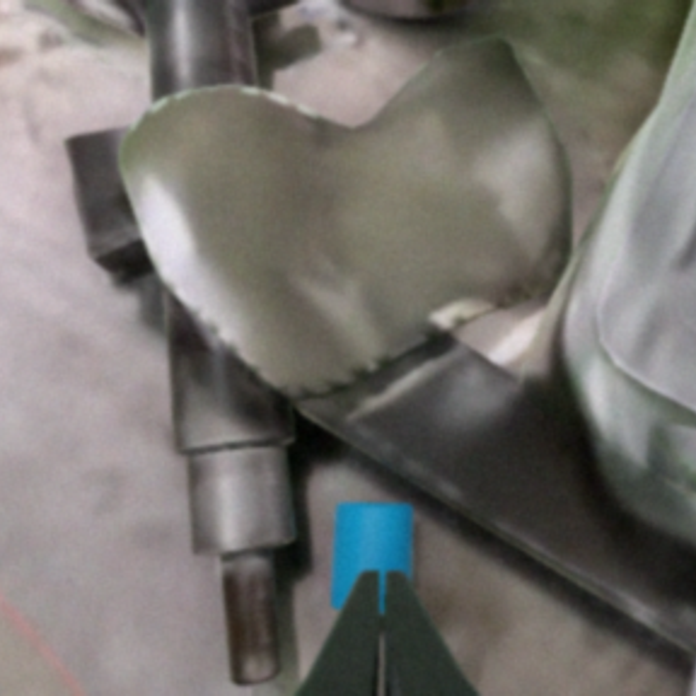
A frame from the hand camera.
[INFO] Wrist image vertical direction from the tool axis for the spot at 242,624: down
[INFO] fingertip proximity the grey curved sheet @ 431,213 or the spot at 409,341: the spot at 409,341
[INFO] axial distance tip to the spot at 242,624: 8 mm
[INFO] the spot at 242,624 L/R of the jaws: left
